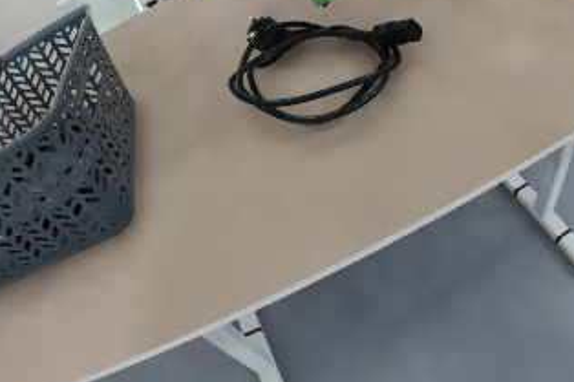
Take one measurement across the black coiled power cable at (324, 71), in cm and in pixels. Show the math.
True size ≈ 13.7 cm
Endpoints: (237, 70), (390, 72)
Size in the image = √((390 - 237)² + (72 - 70)²) = 153 px
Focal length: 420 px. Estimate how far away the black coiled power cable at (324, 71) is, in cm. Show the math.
Distance from the camera = focal length · true size / size in the image = 420 · 13.7 / 153 = 37.6 cm
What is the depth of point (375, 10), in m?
0.47
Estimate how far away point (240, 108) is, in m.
0.40
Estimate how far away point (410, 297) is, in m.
1.17
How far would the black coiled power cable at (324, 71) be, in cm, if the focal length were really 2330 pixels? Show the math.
Distance from the camera = focal length · true size / size in the image = 2330 · 13.7 / 153 = 208.6 cm
